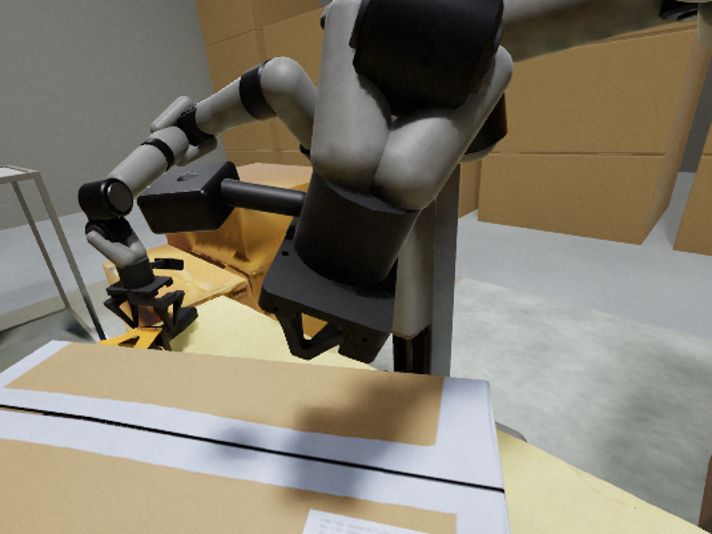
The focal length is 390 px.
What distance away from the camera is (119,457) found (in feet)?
1.082

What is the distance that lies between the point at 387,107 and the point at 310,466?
28.0 centimetres

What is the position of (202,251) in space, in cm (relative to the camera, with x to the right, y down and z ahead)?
(-59.6, -6.2, 146.1)

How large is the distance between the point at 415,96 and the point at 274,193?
0.262 feet

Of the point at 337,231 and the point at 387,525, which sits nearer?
the point at 337,231

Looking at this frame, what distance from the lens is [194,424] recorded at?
36.5 cm

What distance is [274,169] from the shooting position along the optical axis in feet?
5.581

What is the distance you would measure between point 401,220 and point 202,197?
9.5 centimetres

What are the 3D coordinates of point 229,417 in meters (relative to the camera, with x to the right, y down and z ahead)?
(-0.127, 0.150, 0.371)

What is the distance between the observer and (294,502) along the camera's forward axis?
286 mm

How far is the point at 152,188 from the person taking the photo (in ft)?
0.647

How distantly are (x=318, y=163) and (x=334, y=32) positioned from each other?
54mm

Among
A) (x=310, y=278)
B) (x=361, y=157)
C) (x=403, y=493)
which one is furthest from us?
(x=403, y=493)

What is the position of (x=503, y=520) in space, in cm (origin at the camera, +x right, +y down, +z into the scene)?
(10.2, 17.6, 27.1)

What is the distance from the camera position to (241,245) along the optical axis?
1.249 meters

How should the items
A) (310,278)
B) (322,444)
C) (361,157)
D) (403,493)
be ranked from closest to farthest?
(361,157) < (310,278) < (403,493) < (322,444)

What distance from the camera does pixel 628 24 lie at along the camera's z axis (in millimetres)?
379

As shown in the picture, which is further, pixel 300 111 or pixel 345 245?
pixel 300 111

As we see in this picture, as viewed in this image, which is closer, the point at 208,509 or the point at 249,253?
the point at 208,509

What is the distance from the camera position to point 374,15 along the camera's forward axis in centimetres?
15.4

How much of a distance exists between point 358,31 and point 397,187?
0.209 feet

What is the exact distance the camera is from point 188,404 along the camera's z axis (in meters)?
0.392

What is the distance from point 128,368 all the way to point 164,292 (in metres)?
0.830
